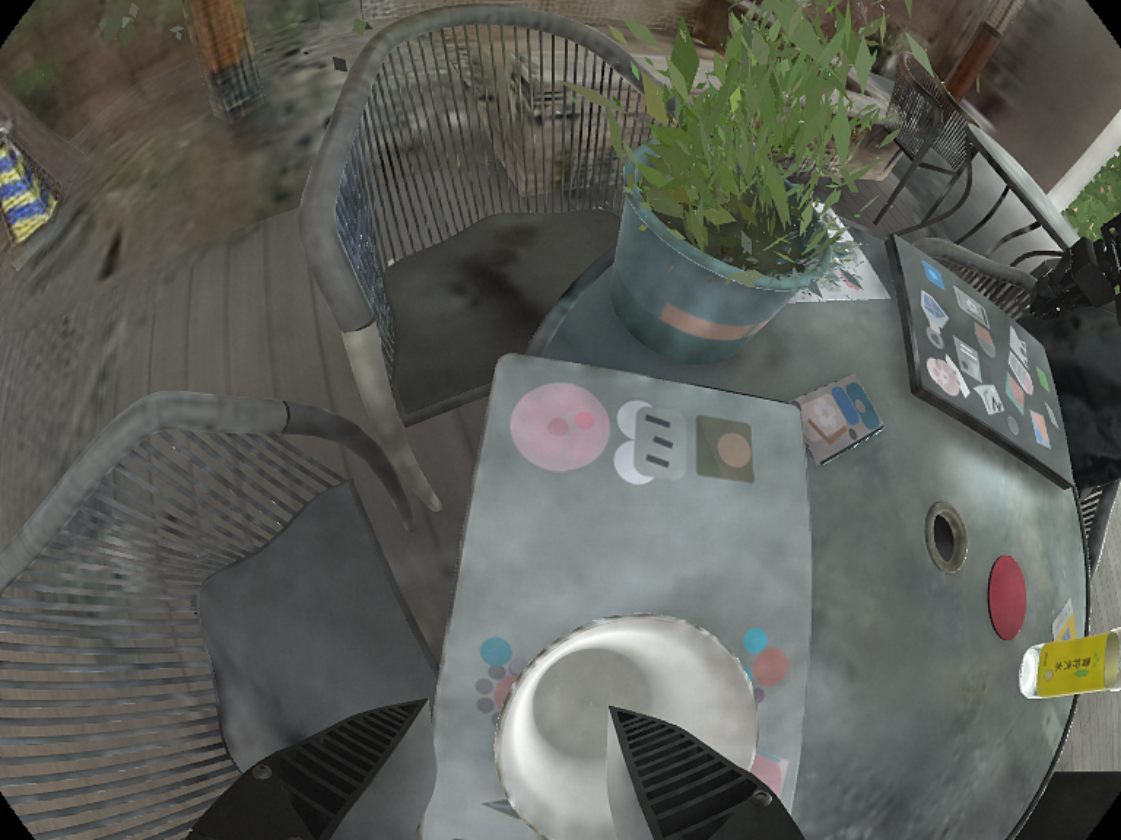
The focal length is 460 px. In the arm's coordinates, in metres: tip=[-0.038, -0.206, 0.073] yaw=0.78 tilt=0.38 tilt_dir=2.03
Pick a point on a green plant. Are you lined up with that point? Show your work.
Green plant: pixel (713, 253)
Where the gripper would land: (514, 712)
Gap right in the picture ≈ 0.109 m
Gap up in the picture ≈ 0.233 m
Picture right, in the arm's axes = (cos(yaw), sin(yaw)) = (cos(0.78), sin(0.78)) = (0.711, 0.703)
Picture up, in the arm's axes = (-sin(yaw), cos(yaw)) = (-0.703, 0.711)
Move = gap right · picture right + gap up · picture up = 0.109 · (0.711, 0.703) + 0.233 · (-0.703, 0.711) = (-0.086, 0.242) m
Target = tip + move = (-0.038, -0.206) + (-0.086, 0.242) = (-0.124, 0.036) m
Distance to move = √((-0.086)² + 0.242²) = 0.257 m
Lined up (within 0.02 m)? 0.257 ≥ 0.02, so no
